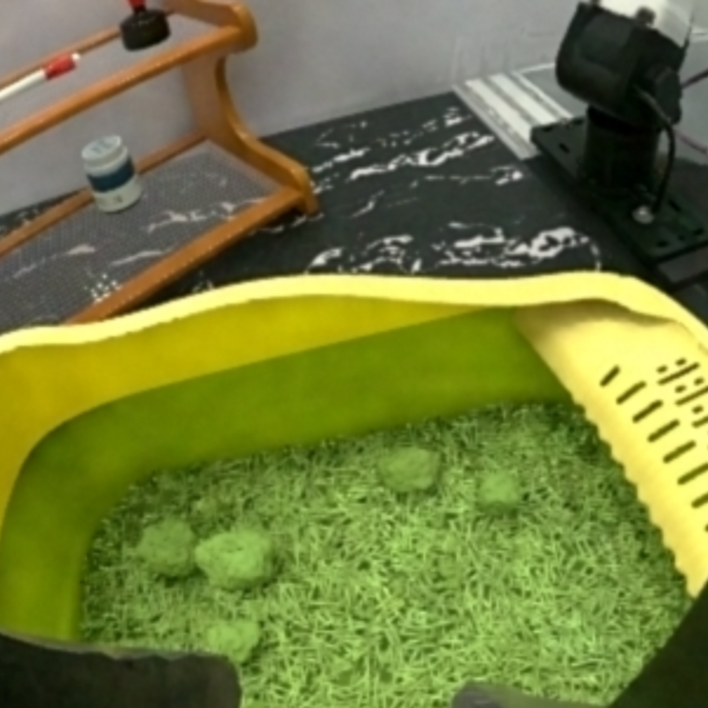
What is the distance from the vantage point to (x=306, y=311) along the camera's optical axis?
0.28 m

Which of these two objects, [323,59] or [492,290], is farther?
[323,59]

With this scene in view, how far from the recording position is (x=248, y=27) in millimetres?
416

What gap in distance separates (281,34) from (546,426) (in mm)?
459

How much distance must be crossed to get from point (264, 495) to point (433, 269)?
216mm

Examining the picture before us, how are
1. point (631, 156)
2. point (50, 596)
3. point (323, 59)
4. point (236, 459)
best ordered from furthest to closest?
point (323, 59), point (631, 156), point (236, 459), point (50, 596)

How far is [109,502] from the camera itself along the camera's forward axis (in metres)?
0.33

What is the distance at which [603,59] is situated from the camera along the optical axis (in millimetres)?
357

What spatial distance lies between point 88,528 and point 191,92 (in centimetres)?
42.1

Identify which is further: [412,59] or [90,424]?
[412,59]

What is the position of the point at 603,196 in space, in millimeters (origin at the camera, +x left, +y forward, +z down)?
(-195, 449, -120)

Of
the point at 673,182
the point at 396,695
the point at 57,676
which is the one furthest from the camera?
the point at 673,182

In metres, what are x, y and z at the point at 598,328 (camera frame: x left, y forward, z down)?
(-0.114, 0.277, -0.010)

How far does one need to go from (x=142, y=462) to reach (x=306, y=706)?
0.15 meters

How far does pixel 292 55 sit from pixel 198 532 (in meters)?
0.48

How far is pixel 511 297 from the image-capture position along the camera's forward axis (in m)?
0.27

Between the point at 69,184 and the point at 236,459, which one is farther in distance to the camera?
the point at 69,184

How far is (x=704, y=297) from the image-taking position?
0.39 metres

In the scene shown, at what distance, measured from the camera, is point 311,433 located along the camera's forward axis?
33.7cm

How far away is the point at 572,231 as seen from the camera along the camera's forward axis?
0.45 metres

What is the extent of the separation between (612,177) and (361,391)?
10.67 inches

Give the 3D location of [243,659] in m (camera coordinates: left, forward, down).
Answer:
(0.052, 0.255, 0.137)

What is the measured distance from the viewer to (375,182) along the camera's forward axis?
534 mm
